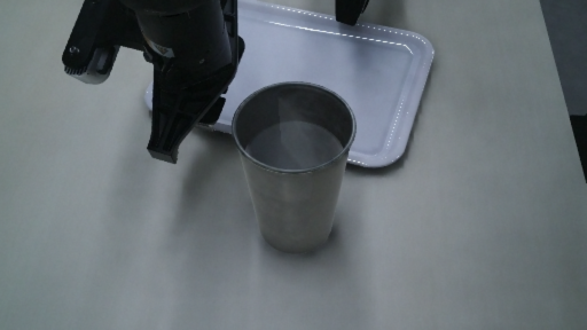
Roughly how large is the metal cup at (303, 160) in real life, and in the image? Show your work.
True span ≈ 13.3 cm
Edge pixels: (280, 82), (326, 239)
Apparent span = √((326 − 280)² + (239 − 82)²) = 164 px
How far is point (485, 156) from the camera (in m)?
0.634
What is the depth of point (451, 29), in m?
0.750
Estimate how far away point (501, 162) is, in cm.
62.9
